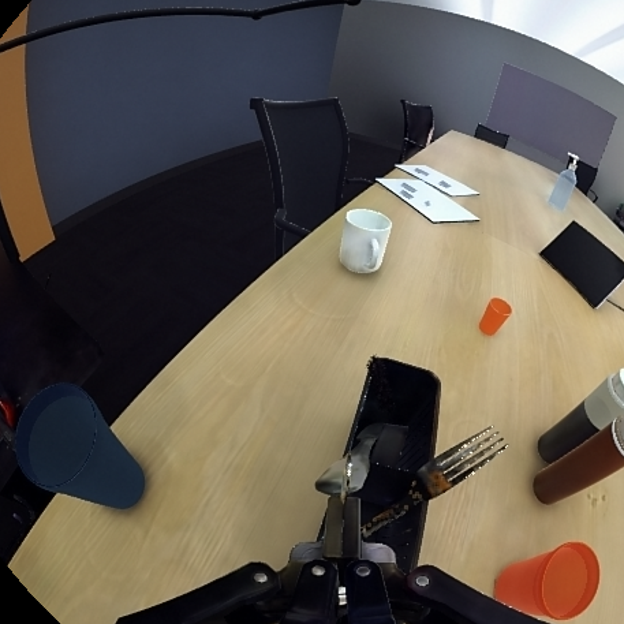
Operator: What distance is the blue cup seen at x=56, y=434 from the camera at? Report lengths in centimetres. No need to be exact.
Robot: ~19 centimetres
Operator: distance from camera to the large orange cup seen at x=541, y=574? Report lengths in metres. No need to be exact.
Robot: ~0.12 metres
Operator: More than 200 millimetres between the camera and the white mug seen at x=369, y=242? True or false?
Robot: True
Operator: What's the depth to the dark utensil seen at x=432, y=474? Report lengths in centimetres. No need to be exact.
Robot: ~16 centimetres
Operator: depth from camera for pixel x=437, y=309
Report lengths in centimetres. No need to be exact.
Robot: ~46 centimetres
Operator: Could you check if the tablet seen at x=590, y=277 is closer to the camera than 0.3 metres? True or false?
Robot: False
